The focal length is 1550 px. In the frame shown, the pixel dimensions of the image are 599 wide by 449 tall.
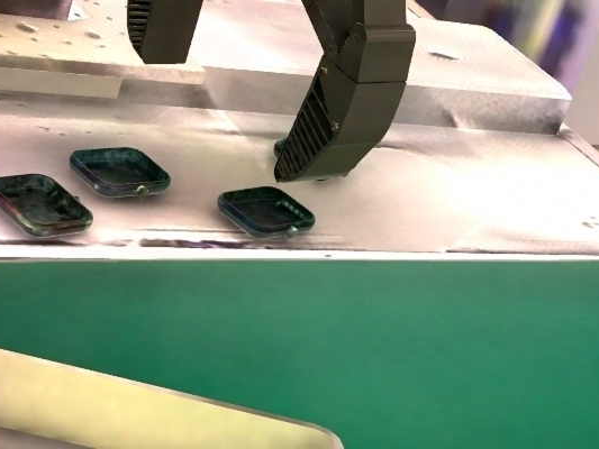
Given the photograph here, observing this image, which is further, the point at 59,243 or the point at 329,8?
the point at 59,243

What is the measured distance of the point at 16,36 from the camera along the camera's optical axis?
2.630ft

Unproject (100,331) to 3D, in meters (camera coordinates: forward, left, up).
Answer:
(0.587, 0.075, -0.041)

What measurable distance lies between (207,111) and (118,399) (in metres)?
0.41

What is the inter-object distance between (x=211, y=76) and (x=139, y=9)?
21.3 cm

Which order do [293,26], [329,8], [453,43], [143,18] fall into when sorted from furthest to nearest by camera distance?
1. [453,43]
2. [293,26]
3. [143,18]
4. [329,8]

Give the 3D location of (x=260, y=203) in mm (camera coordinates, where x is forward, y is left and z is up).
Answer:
(809, 21, 11)

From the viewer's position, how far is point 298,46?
957 mm

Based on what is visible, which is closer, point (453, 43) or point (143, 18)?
point (143, 18)

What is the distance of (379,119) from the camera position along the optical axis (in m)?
0.60

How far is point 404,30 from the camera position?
59.3 centimetres

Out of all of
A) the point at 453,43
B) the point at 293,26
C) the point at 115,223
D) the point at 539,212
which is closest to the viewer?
the point at 115,223

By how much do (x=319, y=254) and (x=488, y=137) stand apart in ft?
0.86

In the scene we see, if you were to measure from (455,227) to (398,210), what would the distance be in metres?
0.03

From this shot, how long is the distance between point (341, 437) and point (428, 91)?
1.457 feet

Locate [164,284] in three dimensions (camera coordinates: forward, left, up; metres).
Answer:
(0.634, 0.055, -0.025)

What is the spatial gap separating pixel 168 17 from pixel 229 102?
0.778 ft

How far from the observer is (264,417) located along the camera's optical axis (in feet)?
1.69

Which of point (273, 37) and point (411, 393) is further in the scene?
point (273, 37)

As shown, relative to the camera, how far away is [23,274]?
1.992 feet

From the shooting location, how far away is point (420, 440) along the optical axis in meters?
0.59

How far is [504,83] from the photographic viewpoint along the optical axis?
3.348ft

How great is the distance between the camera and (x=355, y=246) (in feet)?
2.65
